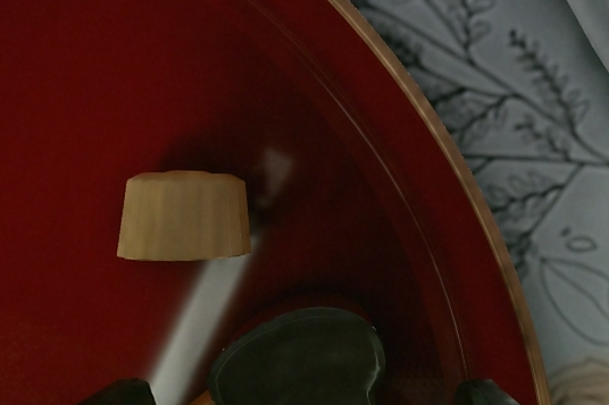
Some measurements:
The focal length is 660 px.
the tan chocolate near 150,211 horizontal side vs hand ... left
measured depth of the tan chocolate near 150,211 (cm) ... 12.1
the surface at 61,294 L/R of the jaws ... left
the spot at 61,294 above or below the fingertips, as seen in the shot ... above
